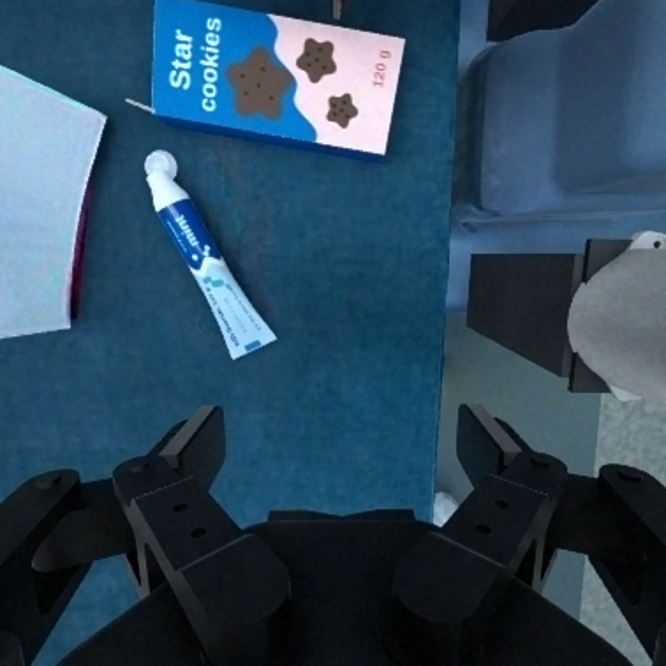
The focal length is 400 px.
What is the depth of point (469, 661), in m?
0.053
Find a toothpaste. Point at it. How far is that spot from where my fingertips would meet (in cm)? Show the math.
Where the fingertips would meet: at (341, 423), depth ≈ 15.2 cm
Toothpaste: at (168, 203), depth ≈ 37.1 cm
Forward = object depth − fingertip depth = 37.1 − 15.2 = 21.9 cm
Right of the fingertips ≈ -16.4 cm
Down from the fingertips ≈ -15.3 cm
Distance = √(forward² + right² + down²) = √(21.9² + (-16.4)² + (-15.3)²) = 31.3 cm
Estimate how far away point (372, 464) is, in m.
0.465
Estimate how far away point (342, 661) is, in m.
0.054
